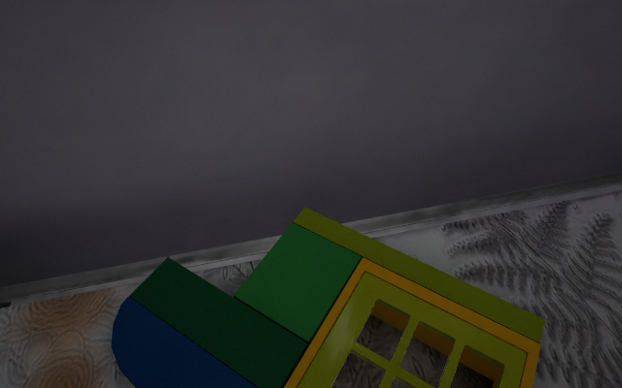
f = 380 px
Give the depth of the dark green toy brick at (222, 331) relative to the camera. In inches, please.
5.0 inches
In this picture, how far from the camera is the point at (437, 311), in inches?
5.1 inches
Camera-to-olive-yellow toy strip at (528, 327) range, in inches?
4.9 inches
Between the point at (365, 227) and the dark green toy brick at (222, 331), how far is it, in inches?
5.3 inches
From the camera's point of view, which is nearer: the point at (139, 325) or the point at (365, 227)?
The point at (139, 325)
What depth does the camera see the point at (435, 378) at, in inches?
5.7 inches
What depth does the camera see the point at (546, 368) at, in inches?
5.8 inches
